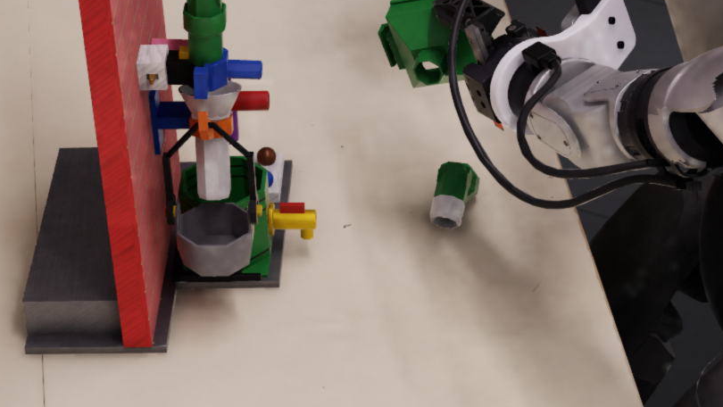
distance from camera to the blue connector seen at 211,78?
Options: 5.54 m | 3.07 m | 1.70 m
1.70 m
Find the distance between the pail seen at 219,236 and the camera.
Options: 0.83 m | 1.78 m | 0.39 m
1.78 m
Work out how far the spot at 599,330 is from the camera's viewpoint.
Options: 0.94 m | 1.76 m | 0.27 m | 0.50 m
1.76 m
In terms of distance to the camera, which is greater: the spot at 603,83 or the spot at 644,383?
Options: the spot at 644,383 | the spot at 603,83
the spot at 644,383
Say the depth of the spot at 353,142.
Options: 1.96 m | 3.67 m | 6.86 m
1.96 m
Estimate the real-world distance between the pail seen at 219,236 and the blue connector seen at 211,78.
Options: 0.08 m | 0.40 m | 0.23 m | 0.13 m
0.13 m
